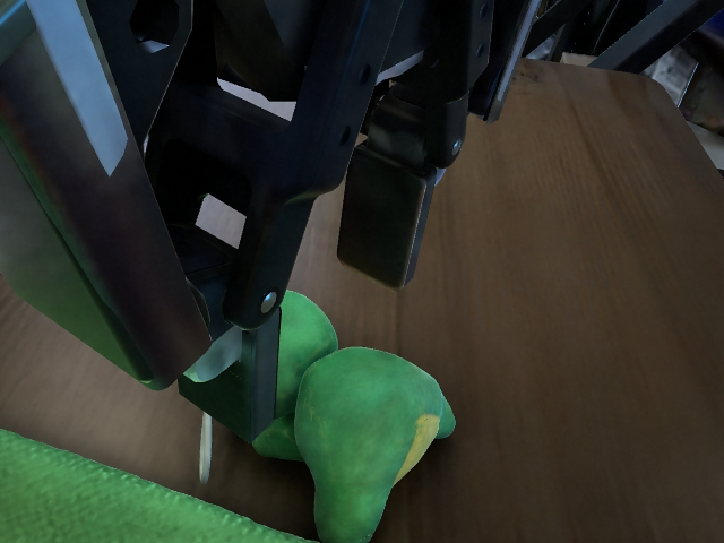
I'd like the distance from the camera to the surface at (579, 466). A rough figure will do. Roughly 19 centimetres
Is the surface at (576, 424) or the surface at (562, 527) the nearer one? The surface at (562, 527)
Estimate the true distance between the surface at (324, 52) and the surface at (562, 527). A rough figure will do. Roughly 14 centimetres
Looking from the camera, how much further away is the surface at (329, 278) than the surface at (325, 414)? A rough figure will do. Roughly 8 centimetres
Let me know the depth of the surface at (324, 52). A rough figure will do. Roughly 9 centimetres
Measure the surface at (329, 278) to the surface at (576, 424), straight line. A rough figure will do. Roughly 10 centimetres
